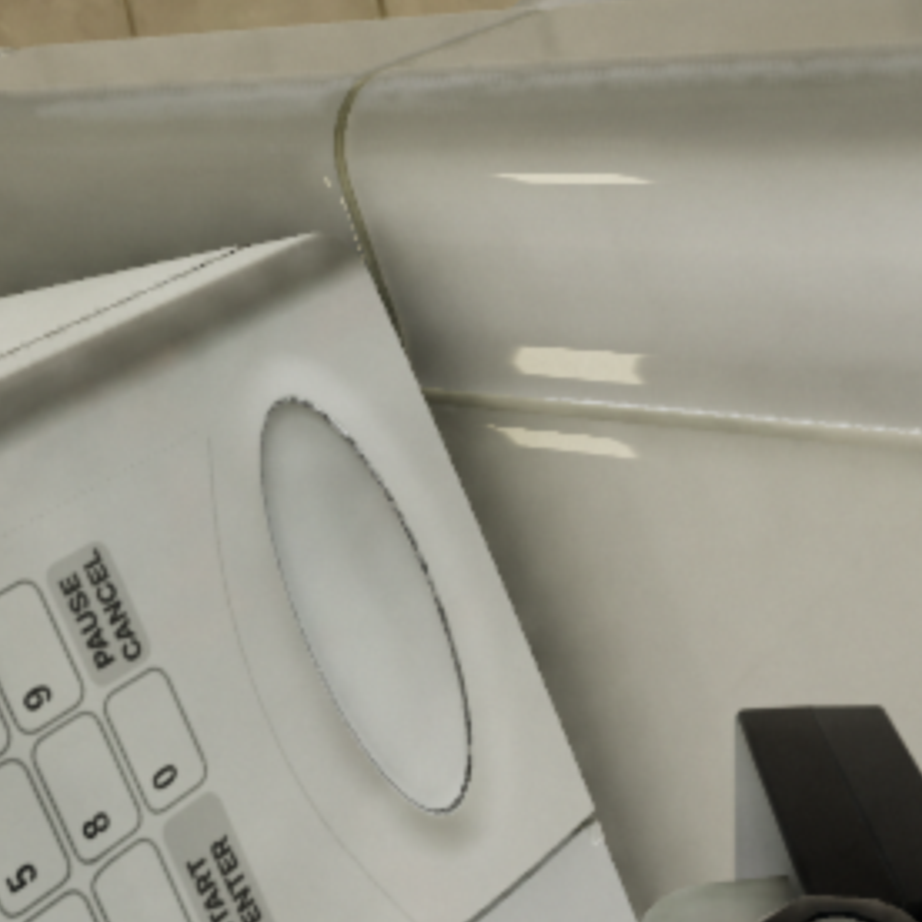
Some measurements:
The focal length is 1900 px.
For the spot at pixel (452, 412), what's the left/right correction for the gripper?
Answer: 2.9 centimetres left
If the hand keeps moving straight where it points, how far until the fingertips are level with the spot at pixel (452, 412)?
Answer: 15.3 centimetres
By how much should the gripper move forward to bring its tips level with the spot at pixel (329, 706)?
Answer: 9.6 centimetres
Say whether the spot at pixel (329, 706) is left of the gripper. Reply YES or NO.
Answer: YES
